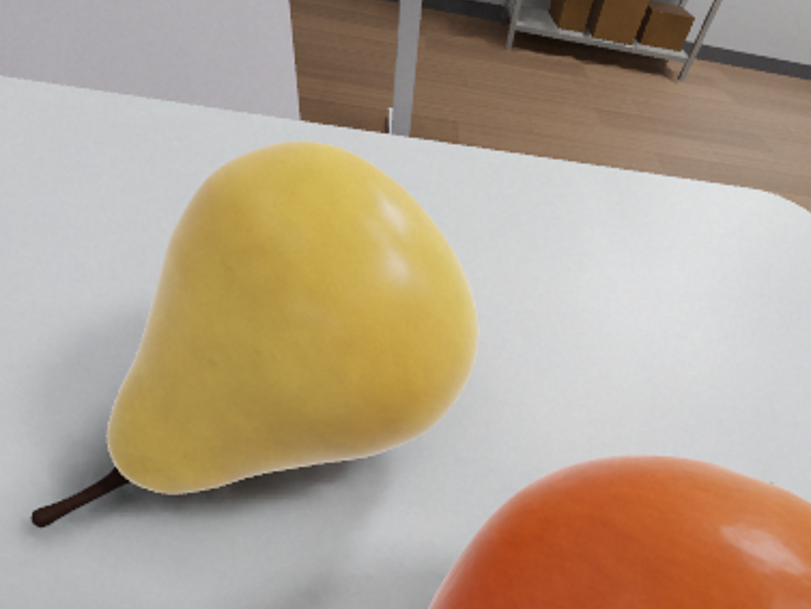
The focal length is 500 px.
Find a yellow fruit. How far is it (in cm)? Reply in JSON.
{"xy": [289, 375], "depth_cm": 8.7}
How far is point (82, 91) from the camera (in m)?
0.232
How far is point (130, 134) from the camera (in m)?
0.216
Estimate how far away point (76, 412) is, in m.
0.129
